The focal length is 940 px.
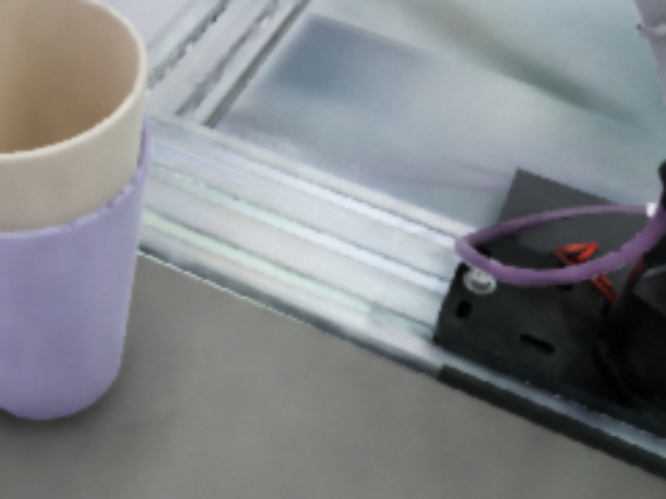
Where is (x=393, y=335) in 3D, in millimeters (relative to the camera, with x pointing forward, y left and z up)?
(441, -27, -39)

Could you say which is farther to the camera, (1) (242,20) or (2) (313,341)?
(1) (242,20)

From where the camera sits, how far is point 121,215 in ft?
1.004

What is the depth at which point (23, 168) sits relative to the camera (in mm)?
261

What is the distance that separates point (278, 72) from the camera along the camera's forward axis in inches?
22.13

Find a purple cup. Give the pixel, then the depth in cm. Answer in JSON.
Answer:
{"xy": [69, 281], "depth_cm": 31.1}

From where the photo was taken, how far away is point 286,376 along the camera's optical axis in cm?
41.9

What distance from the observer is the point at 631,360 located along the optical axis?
1.357 feet

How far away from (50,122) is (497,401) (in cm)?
22.9

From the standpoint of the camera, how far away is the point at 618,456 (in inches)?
16.79

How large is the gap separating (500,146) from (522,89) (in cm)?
5.9

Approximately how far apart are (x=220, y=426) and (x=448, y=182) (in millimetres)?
196

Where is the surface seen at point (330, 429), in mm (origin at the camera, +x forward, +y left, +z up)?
(405, 2, -75)

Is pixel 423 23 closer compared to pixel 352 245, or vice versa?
pixel 352 245

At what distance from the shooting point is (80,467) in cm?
37.7

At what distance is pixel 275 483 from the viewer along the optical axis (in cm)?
38.6

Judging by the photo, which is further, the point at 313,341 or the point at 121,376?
the point at 313,341

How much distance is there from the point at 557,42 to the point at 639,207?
6.25 inches
